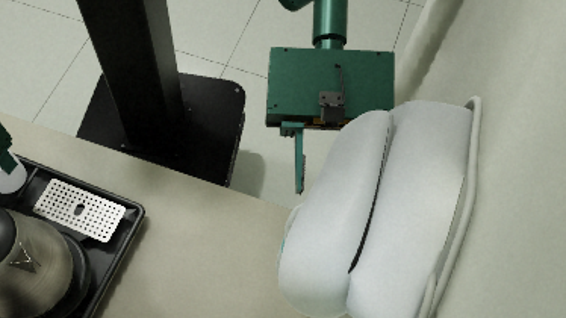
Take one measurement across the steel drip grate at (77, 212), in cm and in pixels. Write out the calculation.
True span: about 7.0 cm
Edge pixels: (71, 228), (86, 192)
Span in pixels = sqrt((86 - 71)^2 + (228 - 192)^2) = 39 px
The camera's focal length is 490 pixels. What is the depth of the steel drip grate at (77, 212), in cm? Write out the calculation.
Distance from the camera = focal length * true span / span in pixels = 490 * 7.0 / 39 = 87.9 cm
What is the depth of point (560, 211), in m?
0.173
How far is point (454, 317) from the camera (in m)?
0.237
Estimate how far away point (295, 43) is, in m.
2.062
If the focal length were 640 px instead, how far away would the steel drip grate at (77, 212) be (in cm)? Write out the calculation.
Distance from the camera = focal length * true span / span in pixels = 640 * 7.0 / 39 = 114.9 cm
